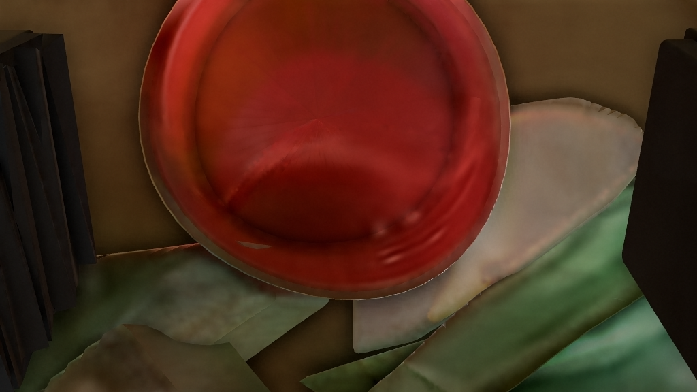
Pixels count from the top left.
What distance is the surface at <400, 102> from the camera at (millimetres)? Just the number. 116
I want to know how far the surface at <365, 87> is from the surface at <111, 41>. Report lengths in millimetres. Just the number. 39
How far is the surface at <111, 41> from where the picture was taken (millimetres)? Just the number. 110
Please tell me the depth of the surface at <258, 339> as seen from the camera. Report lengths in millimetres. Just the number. 114
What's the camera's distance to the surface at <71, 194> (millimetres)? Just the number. 82
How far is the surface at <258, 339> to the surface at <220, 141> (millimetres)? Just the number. 32
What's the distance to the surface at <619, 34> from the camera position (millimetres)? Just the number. 117
